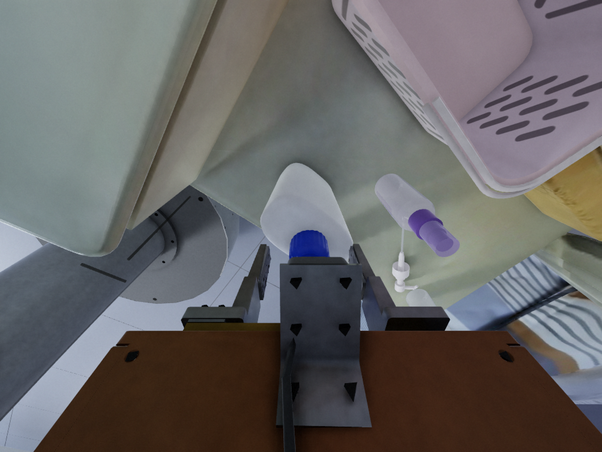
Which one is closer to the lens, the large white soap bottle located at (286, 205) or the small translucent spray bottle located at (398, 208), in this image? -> large white soap bottle
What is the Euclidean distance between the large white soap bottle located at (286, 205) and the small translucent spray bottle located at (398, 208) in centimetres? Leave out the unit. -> 12.3
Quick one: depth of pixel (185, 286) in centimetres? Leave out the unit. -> 73.0
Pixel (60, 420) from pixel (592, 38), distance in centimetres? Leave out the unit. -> 39.7
